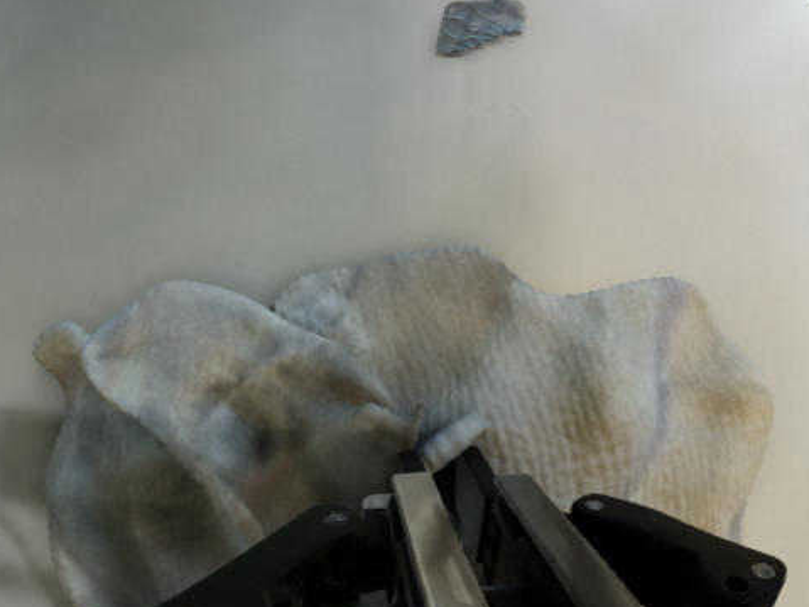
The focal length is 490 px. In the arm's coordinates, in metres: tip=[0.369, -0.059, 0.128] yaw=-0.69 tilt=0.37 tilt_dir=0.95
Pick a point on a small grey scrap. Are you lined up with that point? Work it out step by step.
Small grey scrap: at (456, 27)
Spot straight below the gripper: (423, 465)
Offset right in the picture ~ 0.024 m
Offset up in the picture ~ 0.230 m
Picture right, in the arm's axes = (cos(yaw), sin(yaw)) = (cos(-0.69), sin(-0.69)) = (0.771, -0.637)
Picture up, in the arm's axes = (-sin(yaw), cos(yaw)) = (0.637, 0.771)
Move = offset right * picture right + offset up * picture up = 0.024 * (0.771, -0.637) + 0.230 * (0.637, 0.771) = (0.165, 0.162) m
Target = tip + move = (0.369, -0.059) + (0.165, 0.162) = (0.534, 0.103) m
Distance to move = sqrt(0.165**2 + 0.162**2) = 0.231 m
Lined up (within 0.02 m)? 0.231 >= 0.02, so no
